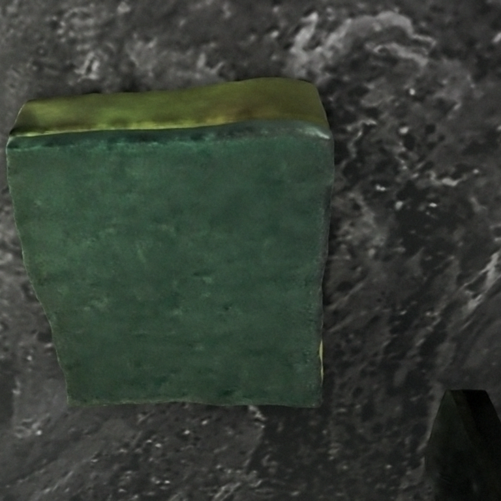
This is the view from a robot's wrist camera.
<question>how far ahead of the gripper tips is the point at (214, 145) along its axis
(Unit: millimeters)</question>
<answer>~27 millimeters</answer>
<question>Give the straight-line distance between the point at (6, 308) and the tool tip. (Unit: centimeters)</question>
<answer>~7.6 centimeters</answer>
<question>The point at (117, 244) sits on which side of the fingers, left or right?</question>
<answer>left</answer>
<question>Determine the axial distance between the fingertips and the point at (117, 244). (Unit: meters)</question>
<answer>~0.030 meters</answer>
